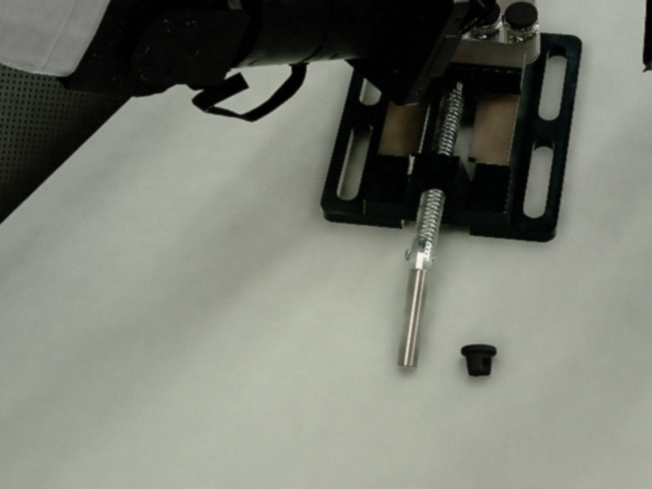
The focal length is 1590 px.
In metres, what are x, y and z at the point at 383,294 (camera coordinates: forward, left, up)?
(0.880, -0.032, -0.028)

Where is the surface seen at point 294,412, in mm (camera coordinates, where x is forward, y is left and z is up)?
(842, 16, -89)

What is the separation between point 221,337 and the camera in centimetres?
87.4

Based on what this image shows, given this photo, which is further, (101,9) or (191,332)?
(191,332)

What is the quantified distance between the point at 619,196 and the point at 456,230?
0.312 ft

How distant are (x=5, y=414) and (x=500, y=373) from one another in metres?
0.27

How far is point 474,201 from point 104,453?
9.61 inches

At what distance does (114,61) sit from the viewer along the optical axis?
0.66 meters

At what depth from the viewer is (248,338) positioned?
34.34 inches

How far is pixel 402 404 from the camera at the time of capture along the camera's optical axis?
837mm

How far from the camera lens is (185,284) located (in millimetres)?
898

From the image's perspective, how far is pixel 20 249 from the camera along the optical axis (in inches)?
36.44

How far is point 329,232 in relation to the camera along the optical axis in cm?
90.9

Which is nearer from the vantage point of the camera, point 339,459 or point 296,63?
point 296,63

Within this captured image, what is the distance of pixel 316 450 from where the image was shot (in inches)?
32.55

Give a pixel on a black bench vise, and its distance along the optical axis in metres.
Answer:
(462, 200), 0.874 metres

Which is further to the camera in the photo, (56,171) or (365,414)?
(56,171)

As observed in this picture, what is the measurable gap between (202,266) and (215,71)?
0.23m

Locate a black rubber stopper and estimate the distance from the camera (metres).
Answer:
(517, 18), 0.909 metres
